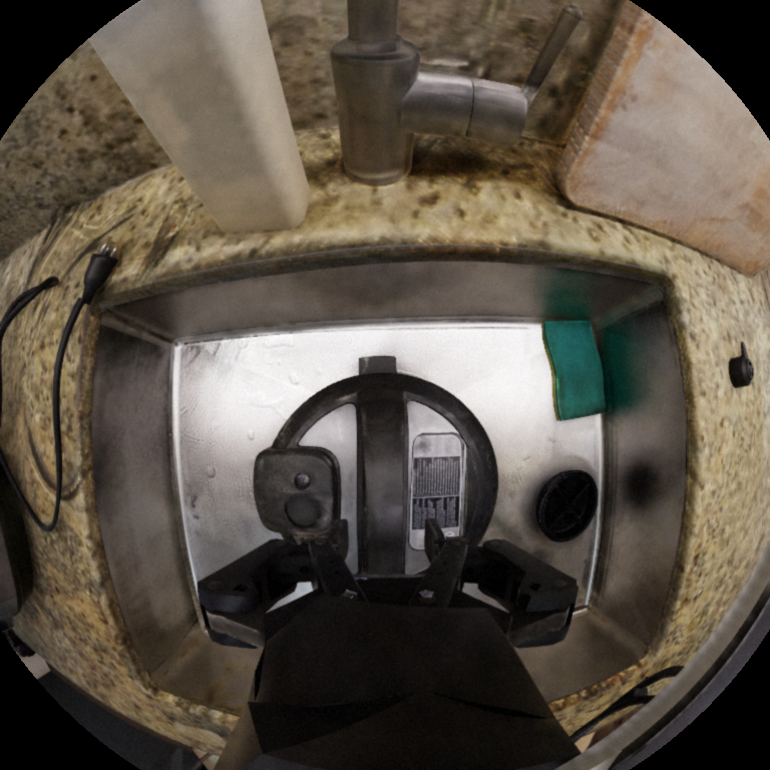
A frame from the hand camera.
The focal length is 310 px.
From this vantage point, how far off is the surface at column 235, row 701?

About 17.0 centimetres

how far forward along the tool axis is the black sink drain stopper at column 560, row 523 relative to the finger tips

About 12.1 centimetres

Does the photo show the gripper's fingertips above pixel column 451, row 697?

Yes

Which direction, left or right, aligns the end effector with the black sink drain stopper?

Right

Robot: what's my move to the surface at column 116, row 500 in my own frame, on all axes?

25.1 centimetres to the left, 1.2 centimetres down and 2.1 centimetres forward

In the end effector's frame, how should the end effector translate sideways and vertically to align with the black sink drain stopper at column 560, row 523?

20.2 centimetres to the right and 5.6 centimetres down

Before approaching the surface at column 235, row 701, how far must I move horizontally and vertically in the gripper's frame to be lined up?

14.9 centimetres to the left and 21.9 centimetres down

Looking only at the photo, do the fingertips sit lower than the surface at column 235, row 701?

No

